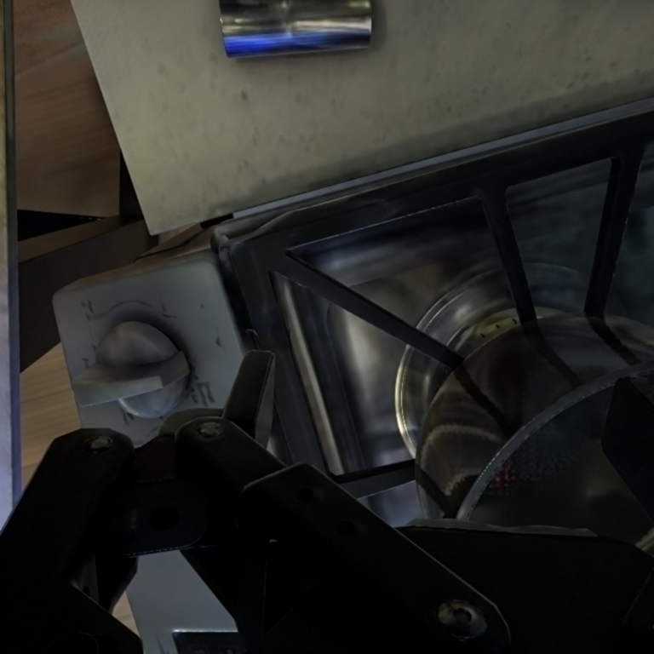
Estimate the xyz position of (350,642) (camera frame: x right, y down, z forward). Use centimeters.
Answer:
(0.3, 3.8, 7.4)

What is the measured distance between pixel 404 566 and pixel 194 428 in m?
0.049

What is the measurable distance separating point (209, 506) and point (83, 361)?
268mm

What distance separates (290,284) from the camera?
0.371 metres

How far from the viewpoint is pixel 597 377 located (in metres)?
0.220

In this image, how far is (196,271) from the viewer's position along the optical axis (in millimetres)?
311

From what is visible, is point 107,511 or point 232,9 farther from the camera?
point 232,9

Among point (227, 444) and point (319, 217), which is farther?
point (319, 217)

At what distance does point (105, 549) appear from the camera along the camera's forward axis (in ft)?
0.351

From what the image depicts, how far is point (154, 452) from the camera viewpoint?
114 mm

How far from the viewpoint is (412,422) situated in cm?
39.5

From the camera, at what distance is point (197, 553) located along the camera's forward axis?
11.5 cm

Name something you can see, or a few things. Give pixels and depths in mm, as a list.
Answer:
- range knob (154, 359): 316 mm

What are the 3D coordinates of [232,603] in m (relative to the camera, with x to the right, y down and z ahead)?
(-0.016, 0.046, 0.104)

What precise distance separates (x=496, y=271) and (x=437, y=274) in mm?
35

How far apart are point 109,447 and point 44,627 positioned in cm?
3.7

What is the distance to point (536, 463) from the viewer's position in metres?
0.328
